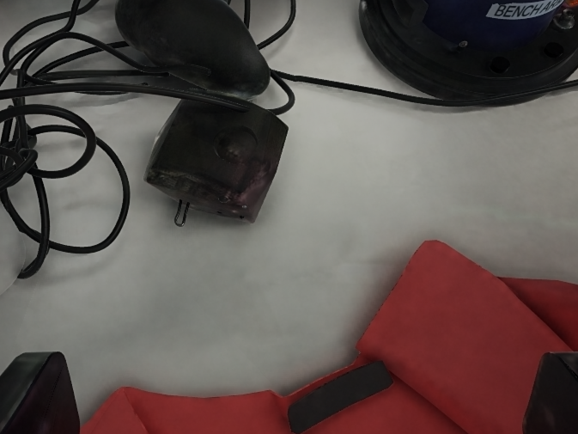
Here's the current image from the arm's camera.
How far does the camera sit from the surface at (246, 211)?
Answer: about 21.8 cm
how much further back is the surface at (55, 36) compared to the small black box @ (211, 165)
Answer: about 6.5 cm
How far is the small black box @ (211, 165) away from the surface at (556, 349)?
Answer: about 18.1 cm
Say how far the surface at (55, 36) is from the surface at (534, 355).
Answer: about 32.7 cm
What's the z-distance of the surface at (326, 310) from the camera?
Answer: about 22.1 cm
